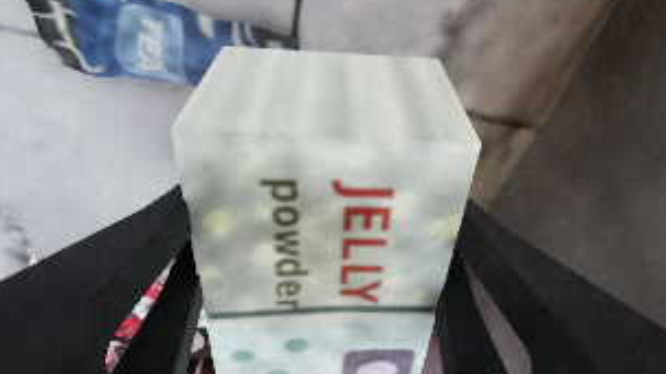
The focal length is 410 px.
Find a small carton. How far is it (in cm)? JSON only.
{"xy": [374, 223], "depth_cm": 9.0}
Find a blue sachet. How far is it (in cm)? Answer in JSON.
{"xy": [86, 36], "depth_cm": 17.7}
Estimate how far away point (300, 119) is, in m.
0.082
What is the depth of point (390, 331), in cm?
11.4
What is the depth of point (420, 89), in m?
0.097
